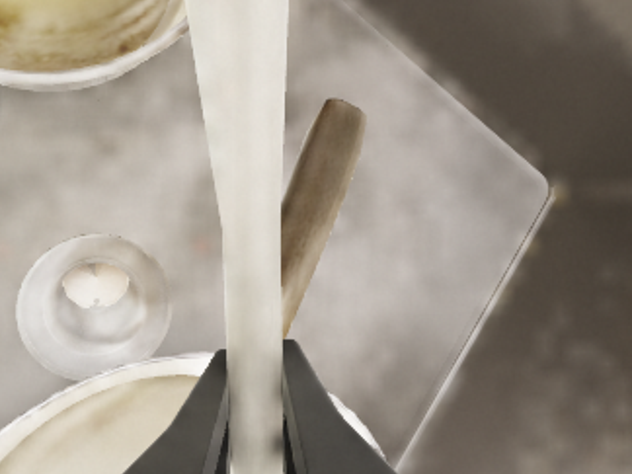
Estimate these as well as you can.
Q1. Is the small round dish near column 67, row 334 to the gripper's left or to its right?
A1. left

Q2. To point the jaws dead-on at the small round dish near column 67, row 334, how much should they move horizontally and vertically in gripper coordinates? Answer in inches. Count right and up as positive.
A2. -5.0, -6.1

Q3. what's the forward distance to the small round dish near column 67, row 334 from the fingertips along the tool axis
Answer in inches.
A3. 7.1

